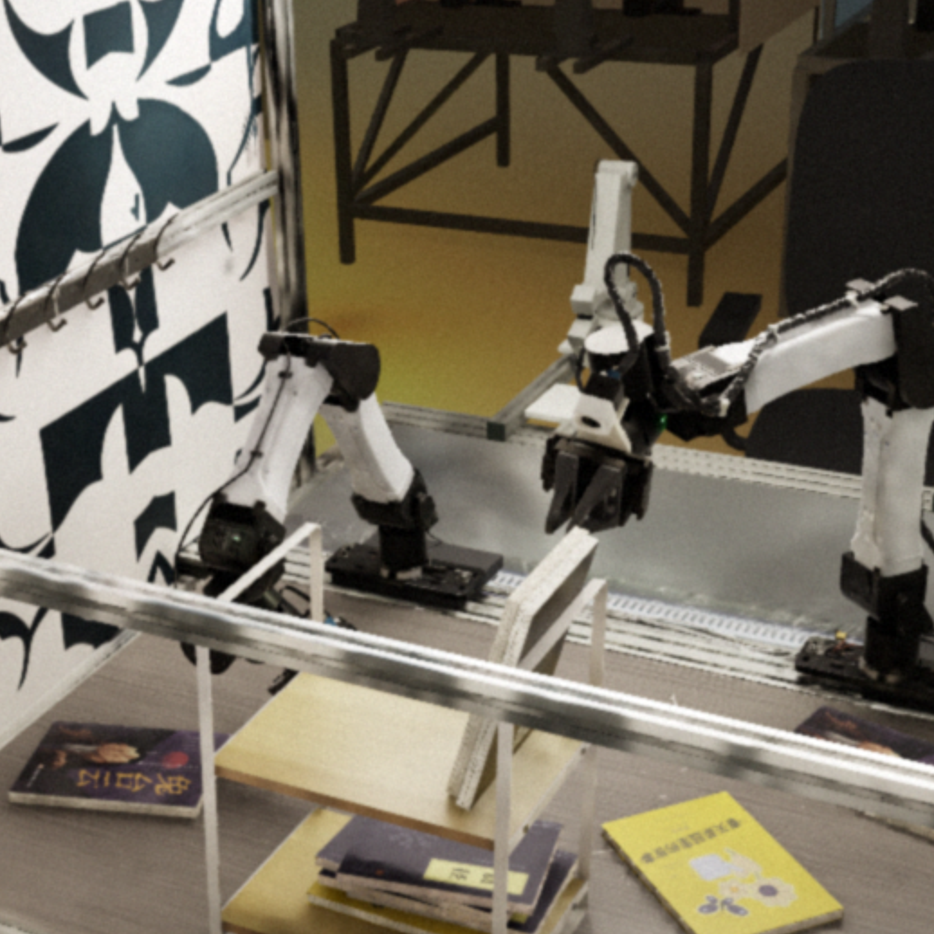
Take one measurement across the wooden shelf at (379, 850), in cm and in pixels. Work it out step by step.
Physical size: about 37.3 cm
Endpoints: (204, 807), (587, 903)
Apparent size = sqrt((587 - 204)^2 + (903 - 807)^2) = 395 px
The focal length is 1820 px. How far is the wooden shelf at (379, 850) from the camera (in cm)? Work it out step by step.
Depth = focal length * physical size / apparent size = 1820 * 37.3 / 395 = 171.9 cm
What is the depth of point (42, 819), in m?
1.915
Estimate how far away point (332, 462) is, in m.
2.708
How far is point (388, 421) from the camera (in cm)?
284.8
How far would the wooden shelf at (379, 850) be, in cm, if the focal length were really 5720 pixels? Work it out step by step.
Depth = focal length * physical size / apparent size = 5720 * 37.3 / 395 = 540.1 cm
